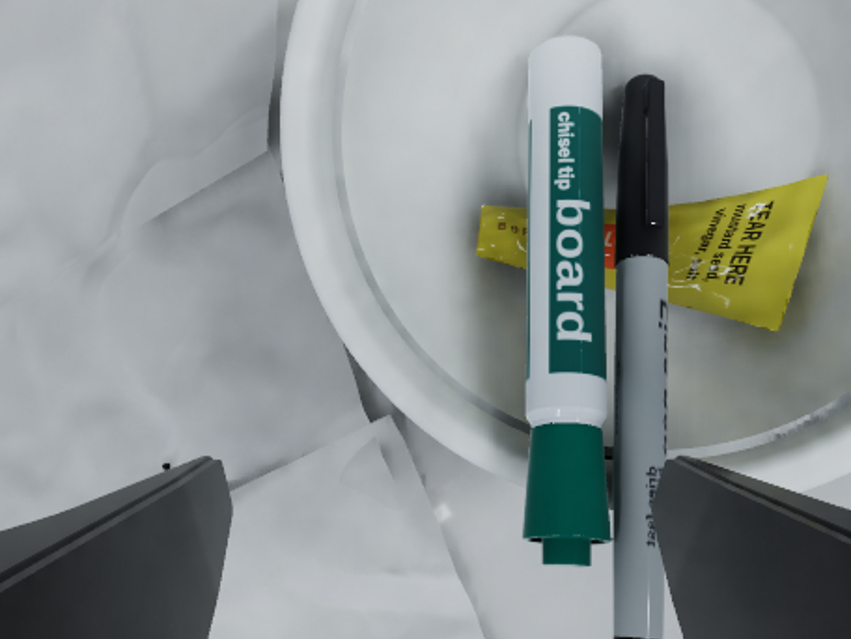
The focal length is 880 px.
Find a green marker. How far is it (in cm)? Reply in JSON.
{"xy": [566, 223], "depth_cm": 19.3}
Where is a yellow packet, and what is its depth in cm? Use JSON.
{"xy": [754, 245], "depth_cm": 21.1}
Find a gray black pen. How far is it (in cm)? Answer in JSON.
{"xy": [644, 600], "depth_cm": 17.2}
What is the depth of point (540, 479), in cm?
18.0
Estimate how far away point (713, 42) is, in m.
0.21
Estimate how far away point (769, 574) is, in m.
0.09
